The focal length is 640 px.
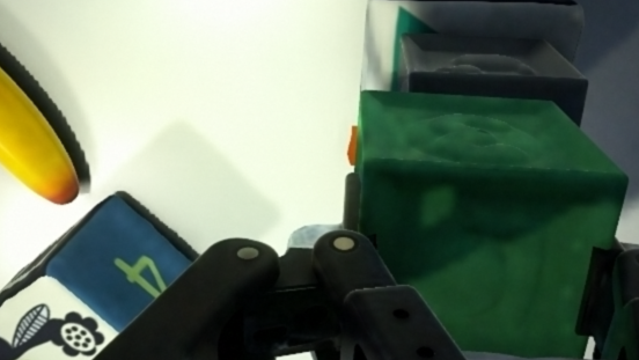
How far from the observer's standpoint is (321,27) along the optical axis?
0.32m

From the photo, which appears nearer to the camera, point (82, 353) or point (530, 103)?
point (530, 103)

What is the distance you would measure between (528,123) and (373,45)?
9.5 centimetres

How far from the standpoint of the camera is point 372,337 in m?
0.09

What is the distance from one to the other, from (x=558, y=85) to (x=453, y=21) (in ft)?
0.20

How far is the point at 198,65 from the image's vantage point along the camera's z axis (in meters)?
0.34

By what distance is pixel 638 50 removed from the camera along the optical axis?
0.31 meters

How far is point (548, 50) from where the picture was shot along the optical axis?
0.22 m

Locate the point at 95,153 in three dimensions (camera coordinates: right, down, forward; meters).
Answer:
(-0.126, -0.015, 0.362)

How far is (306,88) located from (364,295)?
0.799 ft

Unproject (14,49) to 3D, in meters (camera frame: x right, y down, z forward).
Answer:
(-0.161, -0.069, 0.339)

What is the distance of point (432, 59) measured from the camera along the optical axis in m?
0.22

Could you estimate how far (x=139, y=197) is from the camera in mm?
372

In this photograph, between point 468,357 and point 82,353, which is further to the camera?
point 82,353

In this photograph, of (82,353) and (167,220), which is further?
(167,220)

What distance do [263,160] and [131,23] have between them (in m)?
0.10

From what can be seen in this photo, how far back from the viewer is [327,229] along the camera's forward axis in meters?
0.14
